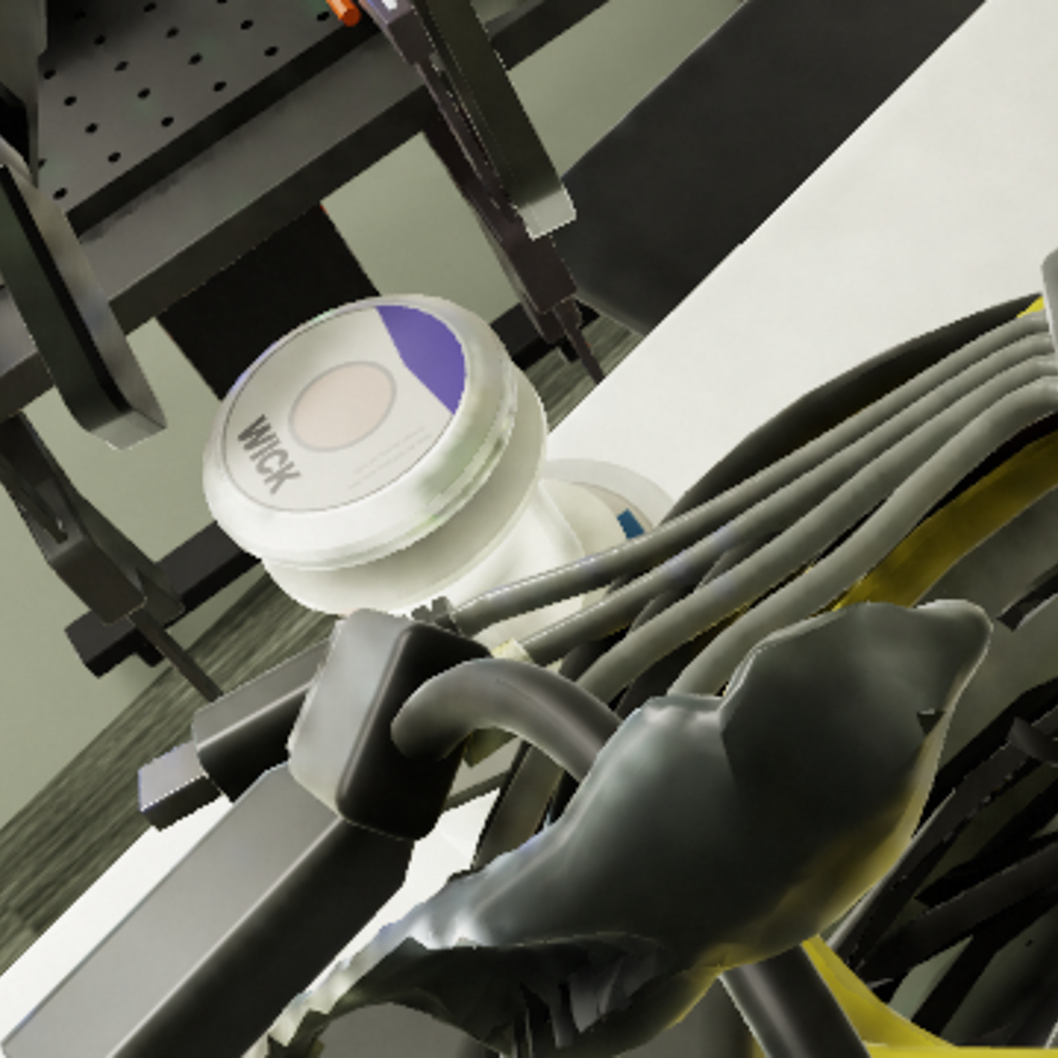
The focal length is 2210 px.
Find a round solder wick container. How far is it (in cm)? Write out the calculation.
Pixel: (304, 427)
Opposite edges: (209, 508), (508, 358)
Size in the image = sqrt((508 - 209)^2 + (508 - 358)^2) = 335 px
Physical size ≈ 4.4 cm
Depth = focal length * physical size / size in the image = 2210 * 4.4 / 335 = 29.0 cm
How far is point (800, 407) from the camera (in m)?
0.214
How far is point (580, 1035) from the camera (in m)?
0.107
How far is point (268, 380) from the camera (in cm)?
29.8
